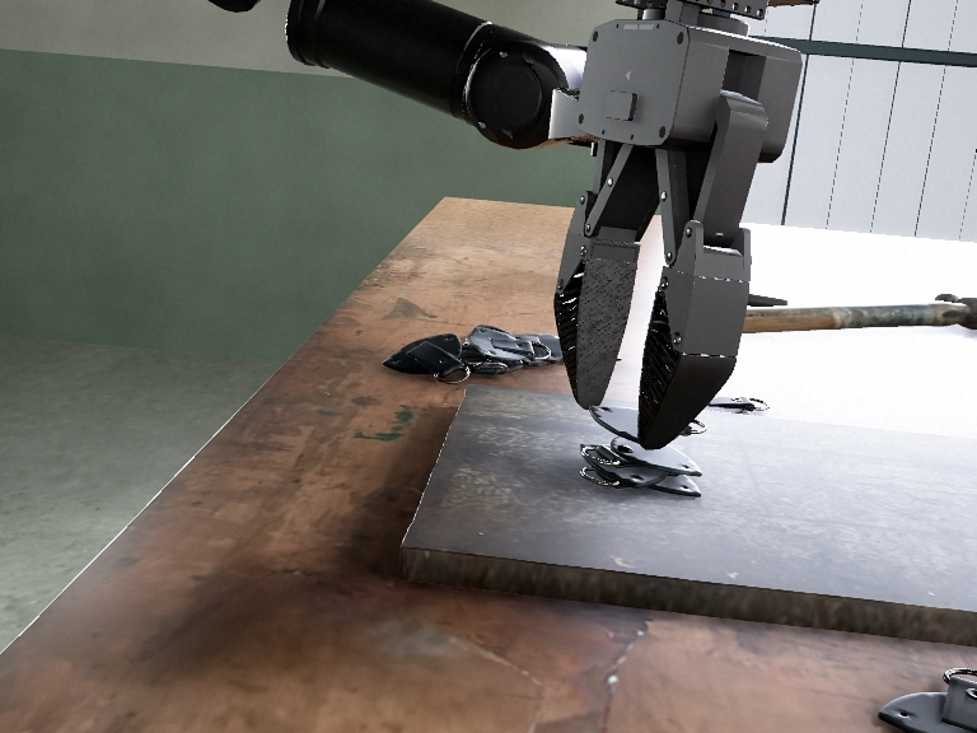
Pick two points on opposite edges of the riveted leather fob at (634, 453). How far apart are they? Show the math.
Real size ~ 5.0 cm
Edge pixels: (582, 448), (692, 460)
Size in pixels = sqrt((692 - 582)**2 + (460 - 448)**2) = 111 px
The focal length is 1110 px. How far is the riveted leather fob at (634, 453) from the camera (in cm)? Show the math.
Depth = focal length * real size / size in pixels = 1110 * 5.0 / 111 = 50.0 cm
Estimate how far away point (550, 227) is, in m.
1.38
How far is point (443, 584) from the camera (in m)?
0.42
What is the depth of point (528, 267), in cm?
109.6
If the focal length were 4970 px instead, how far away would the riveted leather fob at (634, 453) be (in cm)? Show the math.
Depth = focal length * real size / size in pixels = 4970 * 5.0 / 111 = 223.9 cm
